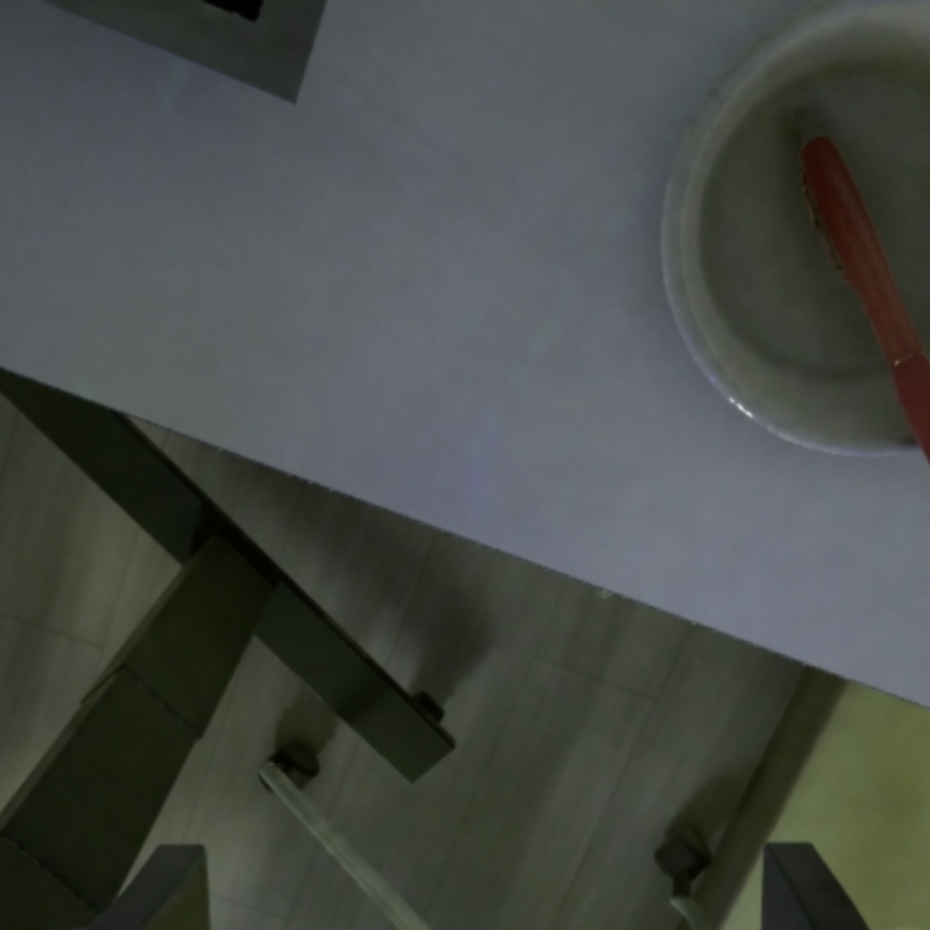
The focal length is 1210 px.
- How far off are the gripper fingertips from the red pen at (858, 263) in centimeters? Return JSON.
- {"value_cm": 24.3}
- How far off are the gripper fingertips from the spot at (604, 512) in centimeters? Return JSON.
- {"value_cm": 25.0}
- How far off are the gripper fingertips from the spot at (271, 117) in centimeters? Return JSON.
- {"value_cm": 28.7}
